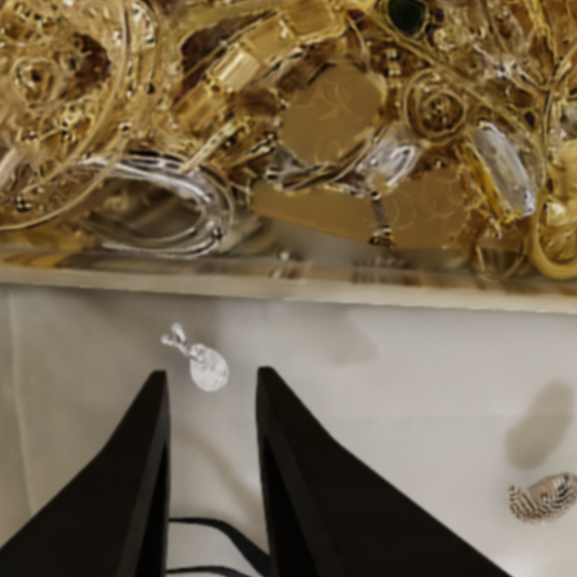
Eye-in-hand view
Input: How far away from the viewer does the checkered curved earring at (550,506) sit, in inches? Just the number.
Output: 6
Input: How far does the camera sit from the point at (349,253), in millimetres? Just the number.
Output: 123
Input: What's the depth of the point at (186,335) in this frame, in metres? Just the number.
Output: 0.12
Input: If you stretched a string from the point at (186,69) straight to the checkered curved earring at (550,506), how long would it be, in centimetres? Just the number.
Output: 17
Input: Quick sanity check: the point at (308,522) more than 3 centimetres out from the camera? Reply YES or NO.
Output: YES.
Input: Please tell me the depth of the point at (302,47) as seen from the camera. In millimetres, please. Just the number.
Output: 96
